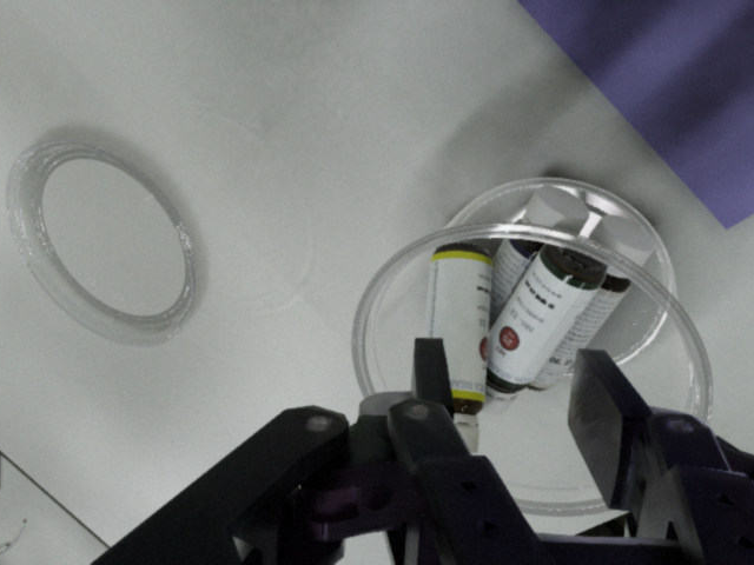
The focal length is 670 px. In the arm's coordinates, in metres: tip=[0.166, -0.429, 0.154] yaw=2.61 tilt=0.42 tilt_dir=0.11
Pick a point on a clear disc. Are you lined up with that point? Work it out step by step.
Clear disc: pixel (127, 277)
Spot straight below the gripper: (551, 250)
Error right in the image: about -0.226 m
Error up in the image: about -0.089 m
Image right, in the arm's axes = (cos(yaw), sin(yaw)) = (cos(2.61), sin(2.61)) = (-0.862, 0.507)
Image up, in the arm's axes = (-sin(yaw), cos(yaw)) = (-0.507, -0.862)
Move = error right * image right + error up * image up = -0.226 * (-0.862, 0.507) + (-0.089) * (-0.507, -0.862) = (0.240, -0.038) m
Goal = tip + move = (0.166, -0.429) + (0.240, -0.038) = (0.406, -0.467) m
Length of the move = sqrt(0.240^2 + (-0.038)^2) = 0.243 m
Lined up (within 0.02 m)? 0.243 >= 0.02, so no
